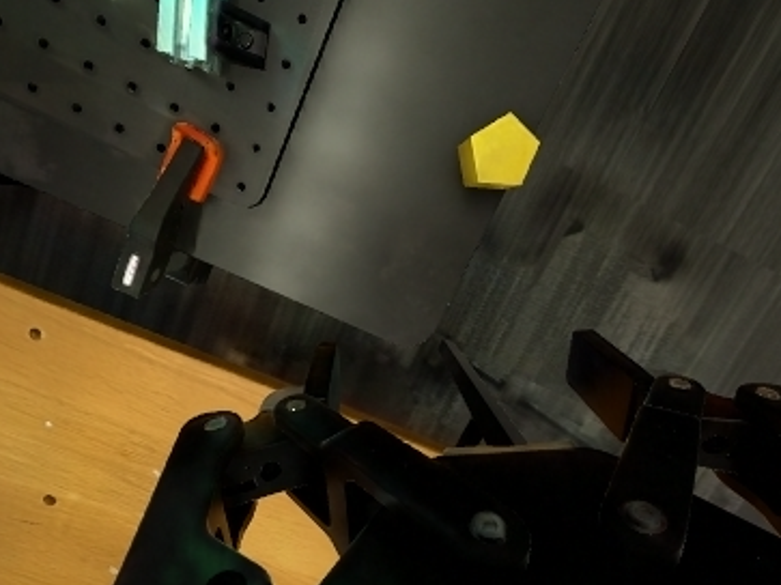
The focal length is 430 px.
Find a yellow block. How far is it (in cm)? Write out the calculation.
Pixel: (513, 151)
Opposite edges: (462, 180), (533, 137)
Span in pixels = √((533 - 462)² + (180 - 137)²) = 83 px
True span ≈ 4.9 cm
Distance from the camera = focal length · true span / span in pixels = 430 · 4.9 / 83 = 25.4 cm
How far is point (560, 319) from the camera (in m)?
1.06
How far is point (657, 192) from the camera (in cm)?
99.8
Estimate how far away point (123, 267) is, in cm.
24.5
